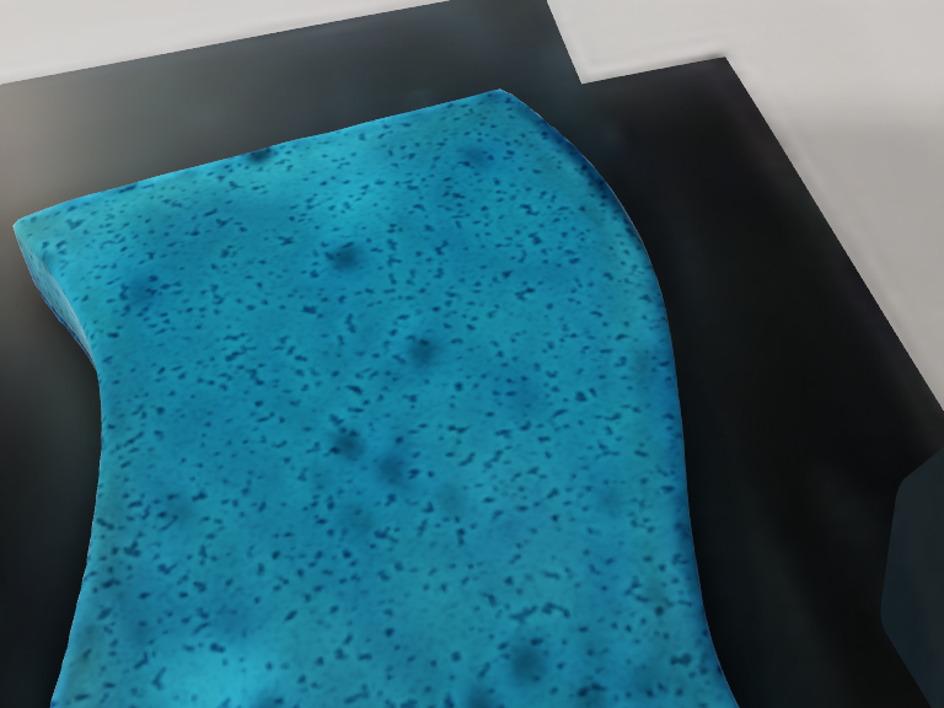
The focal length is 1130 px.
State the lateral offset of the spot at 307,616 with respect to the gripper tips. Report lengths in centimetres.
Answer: left by 0.9
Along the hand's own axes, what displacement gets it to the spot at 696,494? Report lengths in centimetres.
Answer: right by 3.4, down by 2.0 and forward by 4.9
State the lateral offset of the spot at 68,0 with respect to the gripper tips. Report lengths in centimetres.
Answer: left by 5.9
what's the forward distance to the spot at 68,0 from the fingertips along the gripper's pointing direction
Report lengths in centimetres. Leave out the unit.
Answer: 12.0
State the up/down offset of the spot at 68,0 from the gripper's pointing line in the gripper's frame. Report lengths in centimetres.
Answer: up by 3.3
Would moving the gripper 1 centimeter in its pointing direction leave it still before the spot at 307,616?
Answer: Yes
